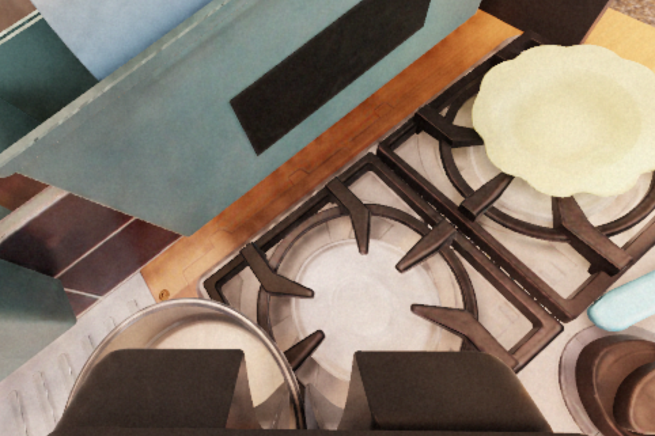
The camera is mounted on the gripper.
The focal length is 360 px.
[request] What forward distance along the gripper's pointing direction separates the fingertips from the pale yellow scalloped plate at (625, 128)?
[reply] 83 millimeters
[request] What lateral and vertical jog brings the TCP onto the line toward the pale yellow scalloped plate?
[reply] 170 millimeters right / 90 millimeters up
